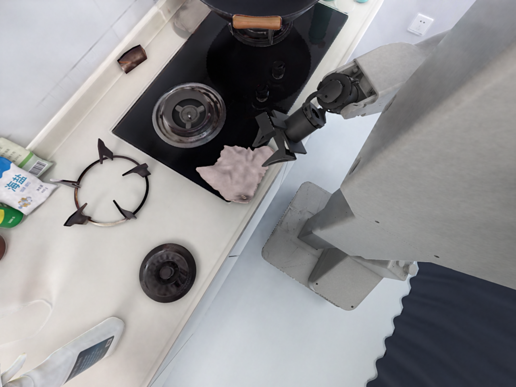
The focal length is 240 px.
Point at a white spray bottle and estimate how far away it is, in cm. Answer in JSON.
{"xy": [54, 374], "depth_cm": 38.8}
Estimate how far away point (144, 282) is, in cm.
56.1
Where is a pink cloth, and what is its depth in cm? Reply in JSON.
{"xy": [244, 173], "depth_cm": 63.1}
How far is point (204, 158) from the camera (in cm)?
66.8
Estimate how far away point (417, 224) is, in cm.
32.5
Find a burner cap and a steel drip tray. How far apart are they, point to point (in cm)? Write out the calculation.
Burner cap: pixel (159, 275), depth ≈ 59.1 cm
Steel drip tray: pixel (176, 95), depth ≈ 71.6 cm
Gap across the image ≈ 49.9 cm
Depth gap = 71.6 − 59.1 = 12.5 cm
Total distance = √(gap across the image² + depth gap²) = √(49.9² + 12.5²) = 51.4 cm
